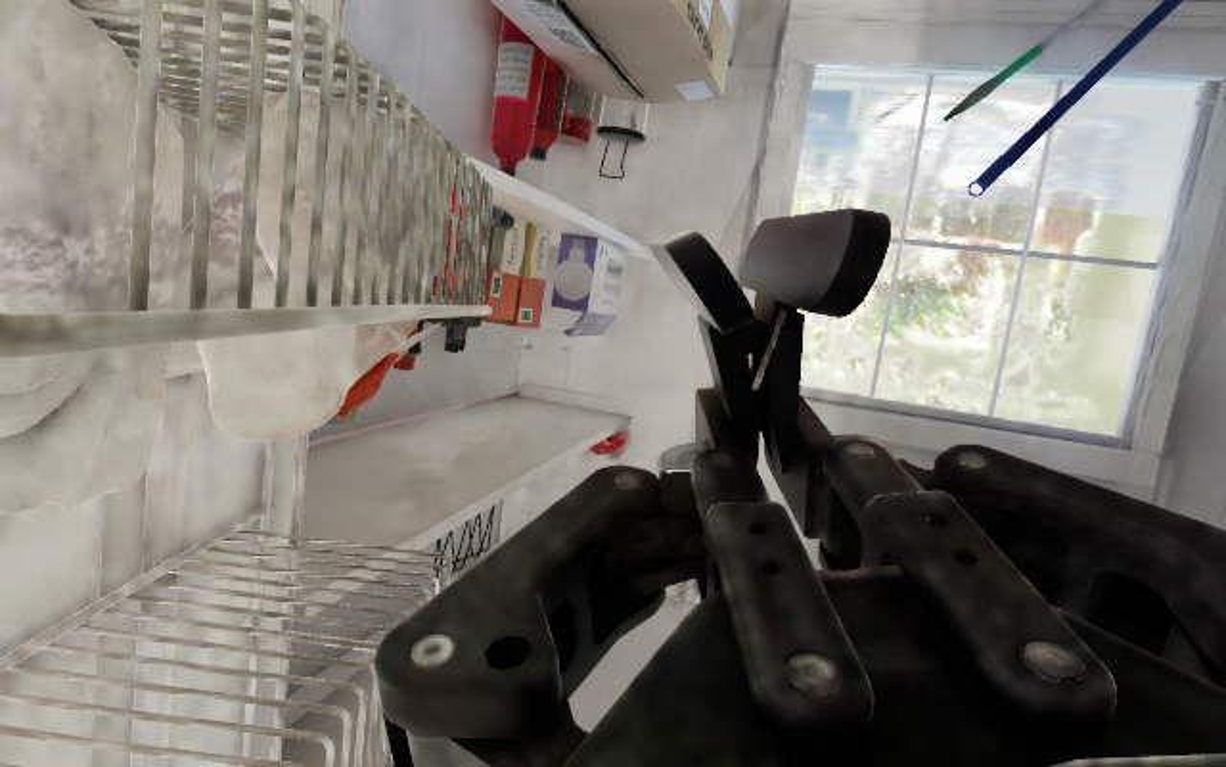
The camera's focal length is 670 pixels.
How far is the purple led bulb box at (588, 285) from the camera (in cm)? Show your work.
Physical size ≈ 18.0 cm
Edges: (581, 335), (595, 237)
Size in the image = √((595 - 581)² + (335 - 237)²) = 99 px
Distance from the camera = focal length × physical size / size in the image = 670 × 18.0 / 99 = 121.8 cm
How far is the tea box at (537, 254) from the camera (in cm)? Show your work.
Physical size ≈ 8.0 cm
Edges: (534, 277), (541, 228)
Size in the image = √((541 - 534)² + (277 - 228)²) = 49 px
Distance from the camera = focal length × physical size / size in the image = 670 × 8.0 / 49 = 109.4 cm
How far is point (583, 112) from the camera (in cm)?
145.8
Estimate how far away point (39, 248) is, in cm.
15.4
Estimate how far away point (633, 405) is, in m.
1.574
